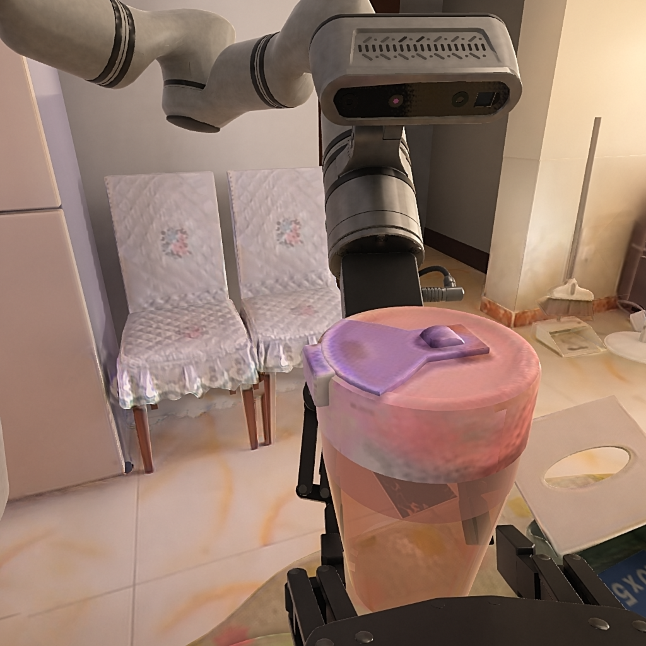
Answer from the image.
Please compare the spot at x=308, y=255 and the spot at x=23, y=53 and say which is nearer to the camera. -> spot at x=23, y=53
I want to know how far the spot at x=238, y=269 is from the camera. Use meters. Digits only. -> 1.91
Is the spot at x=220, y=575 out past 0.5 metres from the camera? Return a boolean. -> True
